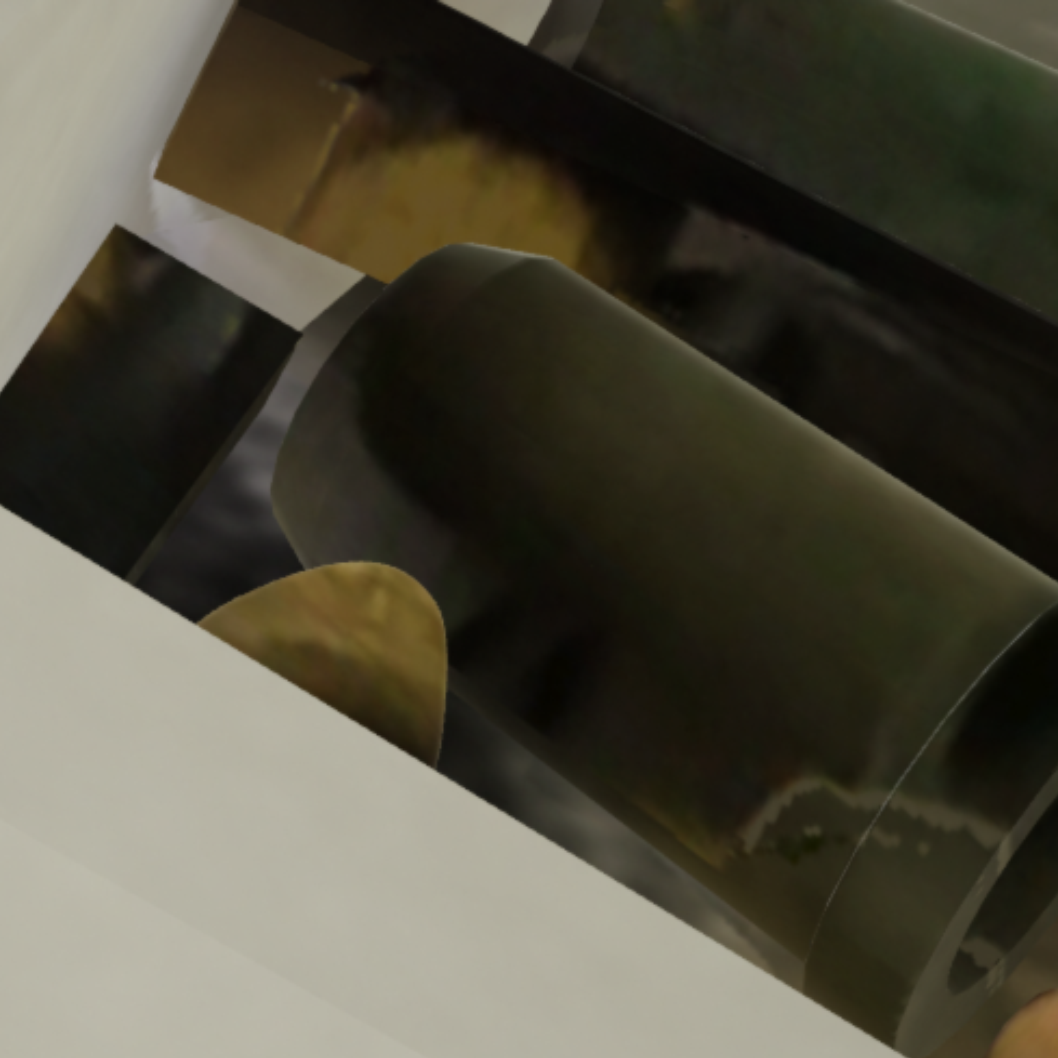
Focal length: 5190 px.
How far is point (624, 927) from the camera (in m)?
0.46
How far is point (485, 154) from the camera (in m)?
0.63
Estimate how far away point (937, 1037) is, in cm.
56.8
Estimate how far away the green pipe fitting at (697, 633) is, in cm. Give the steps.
Physical size ≈ 4.7 cm
Edges: (591, 800), (825, 432)
Size in the image = √((825 - 591)² + (800 - 432)²) = 436 px
Depth = focal length × physical size / size in the image = 5190 × 4.7 / 436 = 55.9 cm
